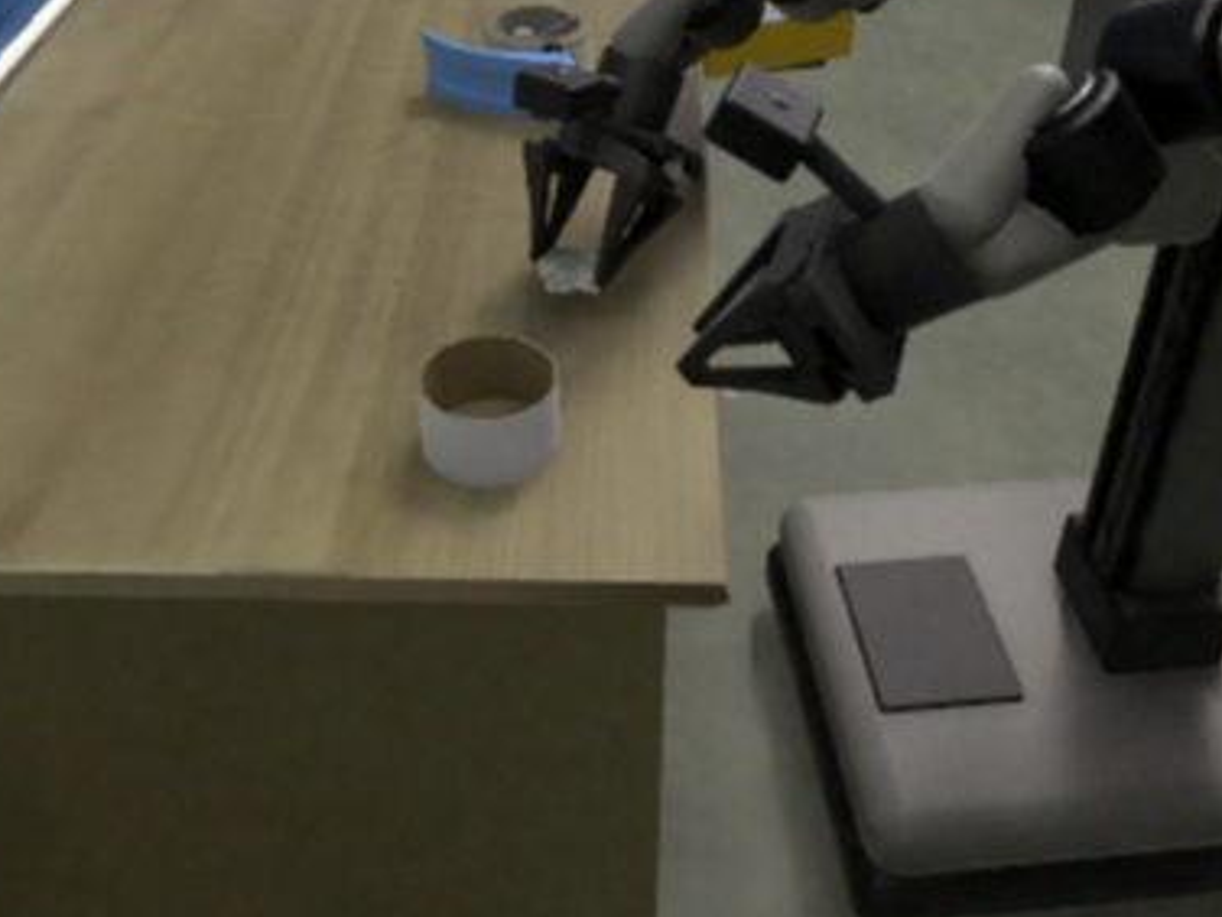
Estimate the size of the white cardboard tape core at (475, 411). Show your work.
Physical size ≈ 7.8 cm
Edges: (419, 411), (559, 411)
Apparent size = 559 - 419 = 140 px
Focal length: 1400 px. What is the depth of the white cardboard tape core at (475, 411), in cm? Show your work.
Depth = focal length × physical size / apparent size = 1400 × 7.8 / 140 = 78.0 cm
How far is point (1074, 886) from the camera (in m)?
1.346
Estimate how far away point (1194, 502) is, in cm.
132.8
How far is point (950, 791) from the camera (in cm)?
131.4
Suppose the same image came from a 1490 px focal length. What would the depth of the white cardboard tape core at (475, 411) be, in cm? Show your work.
Depth = focal length × physical size / apparent size = 1490 × 7.8 / 140 = 83.0 cm
